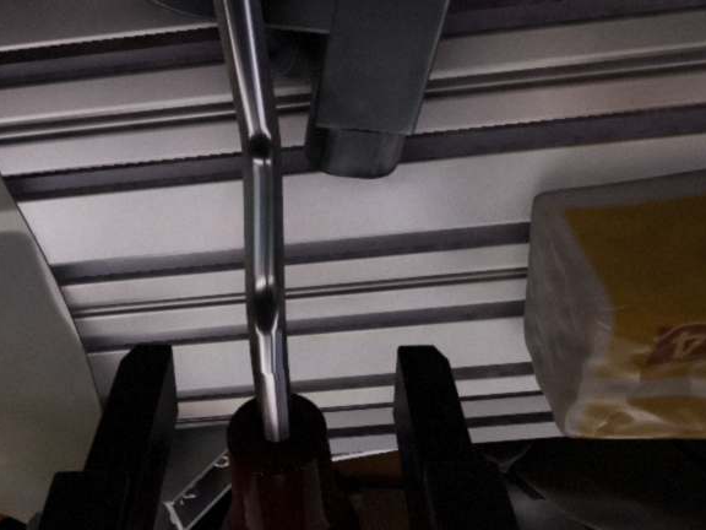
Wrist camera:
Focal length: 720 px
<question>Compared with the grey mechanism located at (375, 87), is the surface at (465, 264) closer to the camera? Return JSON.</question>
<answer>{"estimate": false}</answer>
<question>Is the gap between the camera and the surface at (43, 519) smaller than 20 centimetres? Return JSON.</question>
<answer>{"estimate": true}</answer>
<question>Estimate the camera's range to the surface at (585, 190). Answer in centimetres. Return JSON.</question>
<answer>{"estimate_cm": 22}</answer>
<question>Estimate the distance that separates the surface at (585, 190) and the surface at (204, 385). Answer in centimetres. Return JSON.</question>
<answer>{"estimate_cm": 17}</answer>
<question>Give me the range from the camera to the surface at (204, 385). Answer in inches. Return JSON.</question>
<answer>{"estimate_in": 12}</answer>
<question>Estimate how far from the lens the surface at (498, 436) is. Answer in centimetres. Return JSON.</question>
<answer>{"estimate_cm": 34}</answer>
